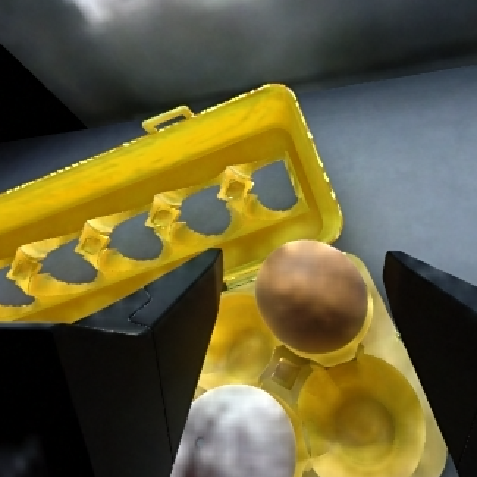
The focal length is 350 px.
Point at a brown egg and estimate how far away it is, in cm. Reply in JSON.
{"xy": [303, 291], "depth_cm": 11.8}
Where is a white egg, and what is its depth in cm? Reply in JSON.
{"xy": [239, 426], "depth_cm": 10.3}
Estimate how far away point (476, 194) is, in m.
0.193
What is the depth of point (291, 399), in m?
0.133
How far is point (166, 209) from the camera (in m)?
0.189
